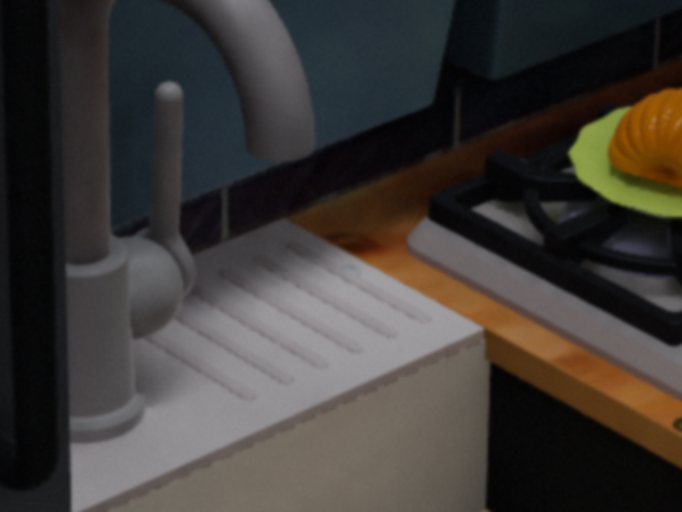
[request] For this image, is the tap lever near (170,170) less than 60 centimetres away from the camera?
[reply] No.
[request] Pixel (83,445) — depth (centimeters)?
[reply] About 118.1 centimetres.
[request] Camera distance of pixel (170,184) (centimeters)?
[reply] About 118.7 centimetres.
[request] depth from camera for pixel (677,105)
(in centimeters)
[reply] About 129.4 centimetres.
